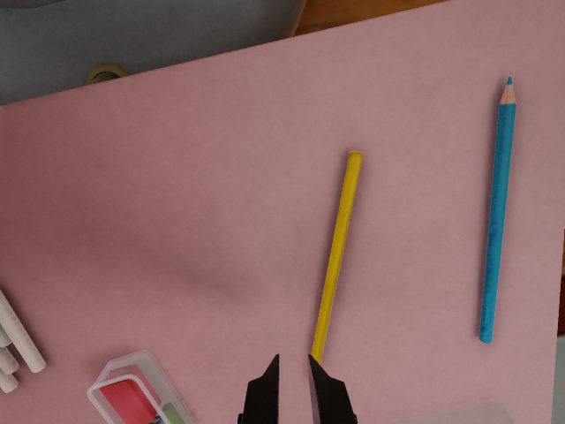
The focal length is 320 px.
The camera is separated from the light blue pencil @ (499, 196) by 17.9 cm.
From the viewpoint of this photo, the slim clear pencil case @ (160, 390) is 21.9 cm away.
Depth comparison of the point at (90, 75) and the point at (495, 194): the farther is the point at (90, 75).
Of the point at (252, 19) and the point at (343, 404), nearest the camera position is the point at (343, 404).
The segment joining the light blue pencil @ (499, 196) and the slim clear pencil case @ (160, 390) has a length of 24.7 cm.
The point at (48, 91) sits 38.7 cm from the camera.
